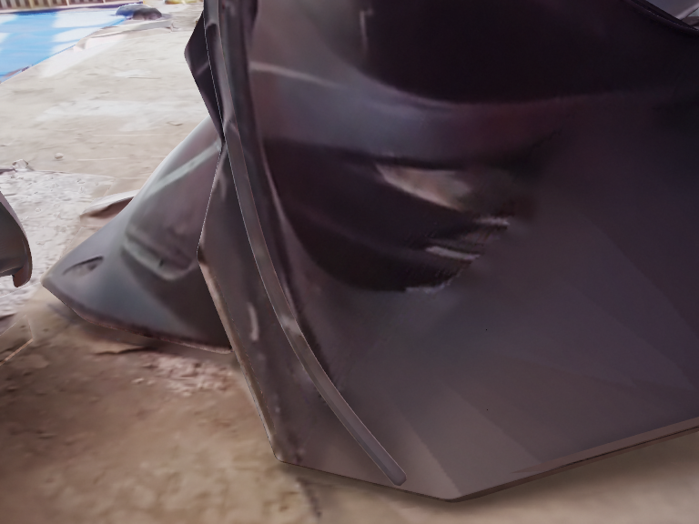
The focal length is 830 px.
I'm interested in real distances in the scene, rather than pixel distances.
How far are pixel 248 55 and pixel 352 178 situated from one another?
9.7 cm

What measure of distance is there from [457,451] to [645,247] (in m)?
0.18

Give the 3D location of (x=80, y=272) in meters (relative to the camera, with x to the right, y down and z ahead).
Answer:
(-0.204, 0.008, 0.632)

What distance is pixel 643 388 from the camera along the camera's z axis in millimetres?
459

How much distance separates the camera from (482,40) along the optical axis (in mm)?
535

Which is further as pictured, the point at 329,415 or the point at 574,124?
the point at 574,124

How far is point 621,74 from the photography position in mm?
560

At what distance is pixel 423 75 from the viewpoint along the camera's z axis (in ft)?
1.76

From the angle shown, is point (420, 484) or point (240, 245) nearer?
point (420, 484)

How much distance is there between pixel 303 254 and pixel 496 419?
147 mm

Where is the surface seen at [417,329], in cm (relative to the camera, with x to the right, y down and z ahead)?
(4.0, 4.0, 49.7)

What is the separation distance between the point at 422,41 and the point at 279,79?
0.320 feet

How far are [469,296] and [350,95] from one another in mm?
145

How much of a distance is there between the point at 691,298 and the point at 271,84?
0.916ft

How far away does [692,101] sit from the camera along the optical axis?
56.1cm

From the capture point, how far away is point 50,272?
64.7 centimetres

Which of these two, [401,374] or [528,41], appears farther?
[528,41]

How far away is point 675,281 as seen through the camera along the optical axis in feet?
1.65

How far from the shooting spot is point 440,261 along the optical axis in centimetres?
52.9

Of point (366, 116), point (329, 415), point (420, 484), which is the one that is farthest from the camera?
point (366, 116)

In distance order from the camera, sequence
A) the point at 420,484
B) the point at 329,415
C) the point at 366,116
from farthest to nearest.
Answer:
the point at 366,116 > the point at 329,415 > the point at 420,484

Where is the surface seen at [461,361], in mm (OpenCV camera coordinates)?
(65, 58, 485)

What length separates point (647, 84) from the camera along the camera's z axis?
22.12 inches
